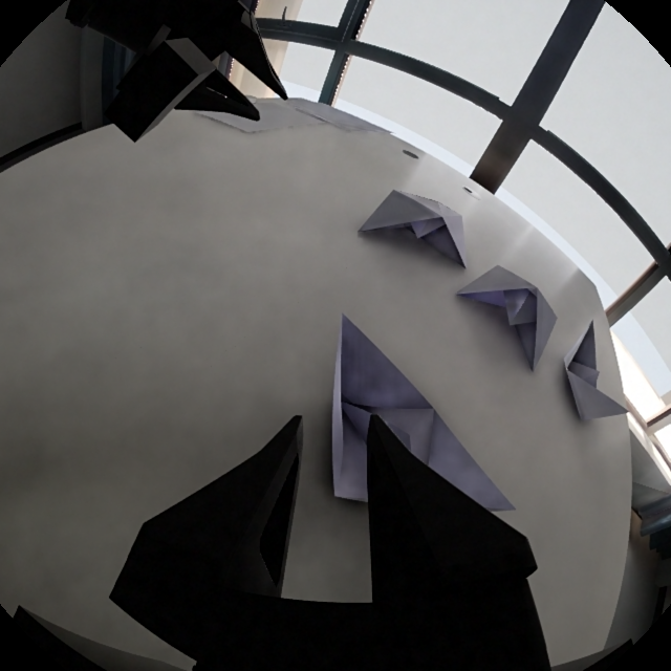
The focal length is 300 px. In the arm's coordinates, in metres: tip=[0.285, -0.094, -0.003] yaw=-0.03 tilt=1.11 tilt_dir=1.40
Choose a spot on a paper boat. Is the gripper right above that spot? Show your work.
Paper boat: pixel (441, 220)
Spot straight below the gripper: (296, 465)
Gap right in the picture ≈ 0.144 m
Gap up in the picture ≈ 0.302 m
Picture right, in the arm's axes = (cos(yaw), sin(yaw)) = (cos(-0.03), sin(-0.03)) = (1.000, -0.030)
Picture up, in the arm's axes = (-sin(yaw), cos(yaw)) = (0.030, 1.000)
Move = gap right × picture right + gap up × picture up = 0.144 × (1.000, -0.030) + 0.302 × (0.030, 1.000) = (0.153, 0.298) m
Goal = tip + move = (0.285, -0.094) + (0.153, 0.298) = (0.438, 0.204) m
Length of the move = √(0.153² + 0.298²) = 0.335 m
Lined up (within 0.02 m)? 0.335 ≥ 0.02, so no
